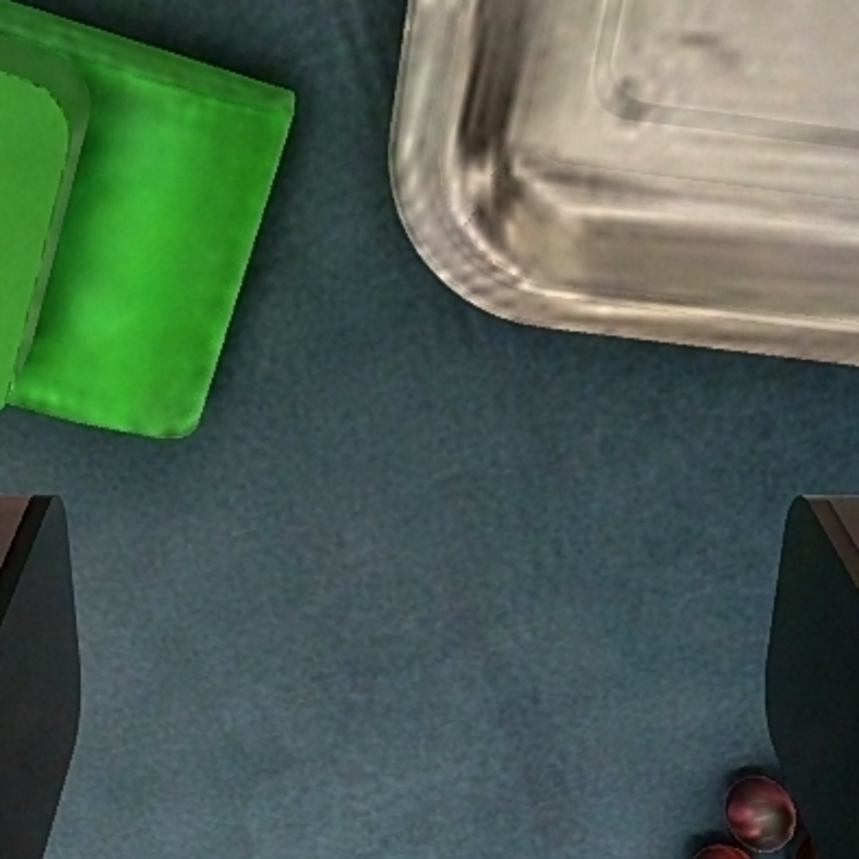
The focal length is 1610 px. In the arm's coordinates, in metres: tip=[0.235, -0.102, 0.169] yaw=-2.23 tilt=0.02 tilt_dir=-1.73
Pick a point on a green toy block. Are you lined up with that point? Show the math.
Green toy block: pixel (114, 267)
Where the gripper would land: (370, 84)
Error right in the picture ≈ -0.045 m
Error up in the picture ≈ -0.026 m
Picture right, in the arm's axes = (cos(yaw), sin(yaw)) = (cos(-2.23), sin(-2.23)) = (-0.612, -0.790)
Picture up, in the arm's axes = (-sin(yaw), cos(yaw)) = (0.790, -0.612)
Move = error right × picture right + error up × picture up = -0.045 × (-0.612, -0.790) + (-0.026) × (0.790, -0.612) = (0.007, 0.051) m
New position = tip + move = (0.235, -0.102) + (0.007, 0.051) = (0.242, -0.051) m
Length of the move = √(0.007² + 0.051²) = 0.051 m
Lined up (within 0.02 m)? 0.051 ≥ 0.02, so no
